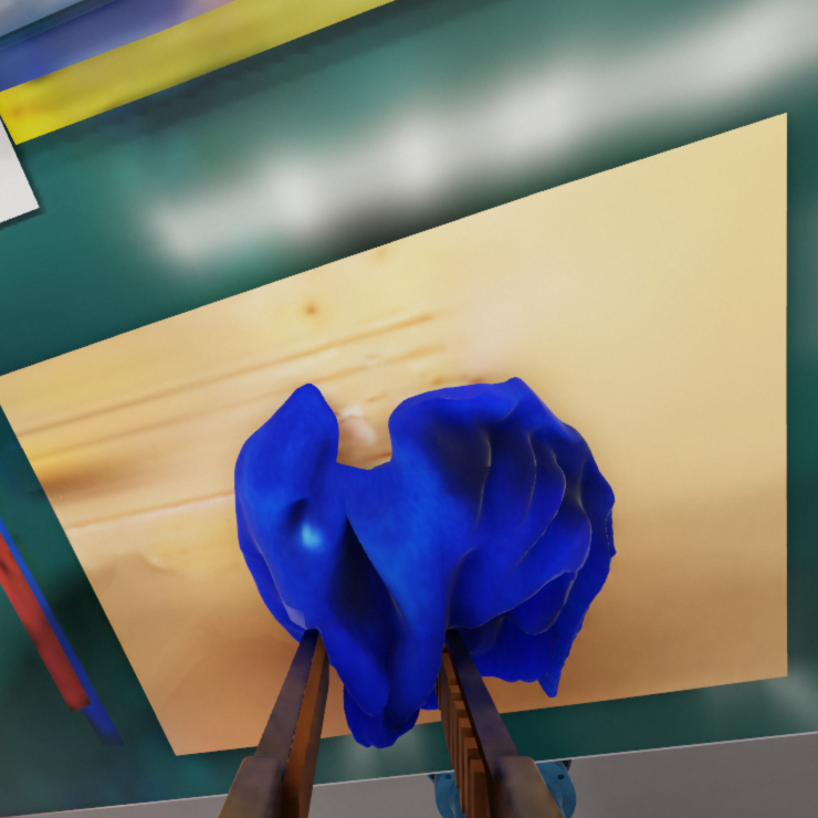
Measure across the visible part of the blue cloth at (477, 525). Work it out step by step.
Actual size ≈ 14.5 cm
Endpoints: (258, 591), (610, 486)
Size in pixels = sqrt((610 - 258)^2 + (591 - 486)^2) = 367 px
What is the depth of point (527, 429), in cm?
12.5
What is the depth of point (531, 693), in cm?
17.9
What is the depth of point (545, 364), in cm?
14.0
